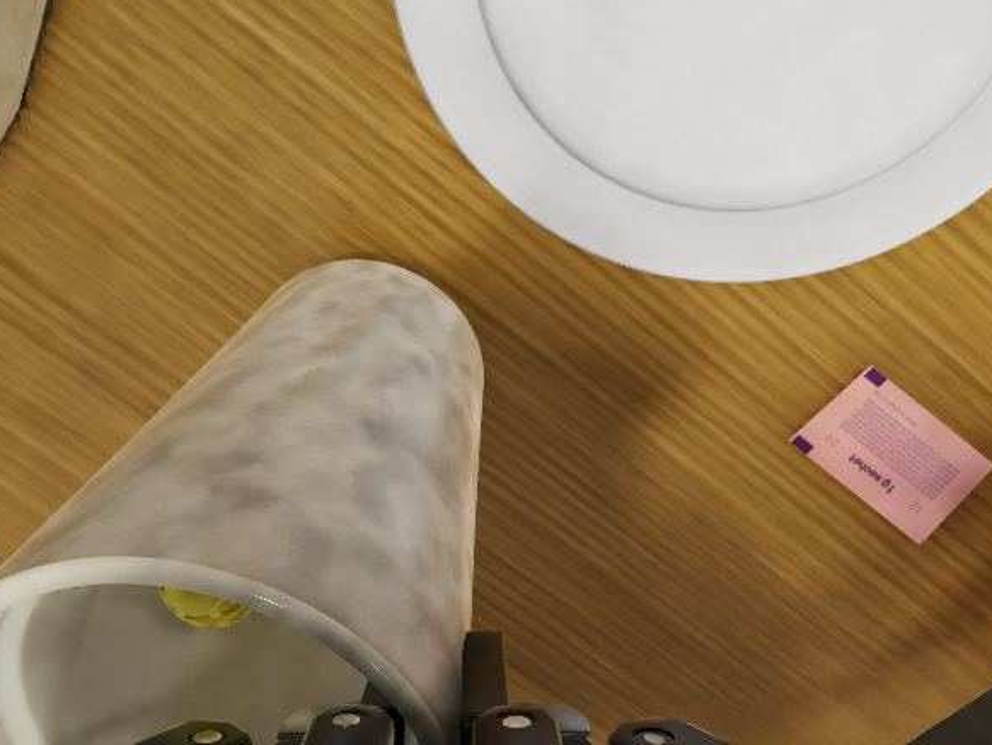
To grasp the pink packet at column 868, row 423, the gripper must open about 35 millimetres.
